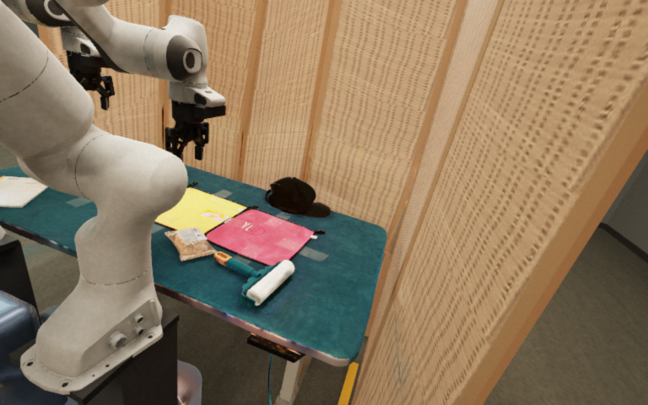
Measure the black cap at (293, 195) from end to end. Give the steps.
Actual size ≈ 27.6 cm
Edge pixels: (270, 184), (329, 214)
Size in pixels = √((329 - 270)² + (214 - 184)²) = 66 px
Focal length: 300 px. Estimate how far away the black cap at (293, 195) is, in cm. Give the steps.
Depth = focal length × actual size / size in pixels = 300 × 27.6 / 66 = 125.5 cm
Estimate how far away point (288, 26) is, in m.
1.35
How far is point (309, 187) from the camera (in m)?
1.27
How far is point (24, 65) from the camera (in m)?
0.29
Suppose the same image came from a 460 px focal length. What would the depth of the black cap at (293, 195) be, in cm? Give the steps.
Depth = focal length × actual size / size in pixels = 460 × 27.6 / 66 = 192.4 cm
